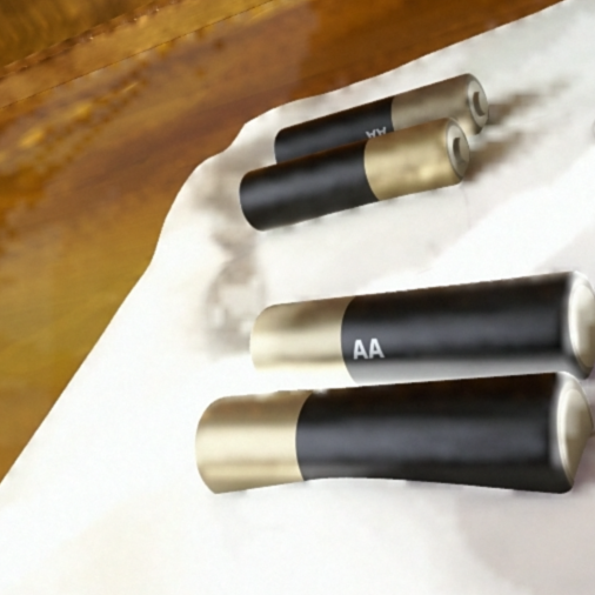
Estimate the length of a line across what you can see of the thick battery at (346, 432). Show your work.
Physical size ≈ 4.9 cm
Edge pixels: (195, 432), (590, 432)
Size in the image = 590 − 195 = 395 px
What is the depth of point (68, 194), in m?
0.320
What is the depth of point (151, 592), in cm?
11.2
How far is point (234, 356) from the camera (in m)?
0.152
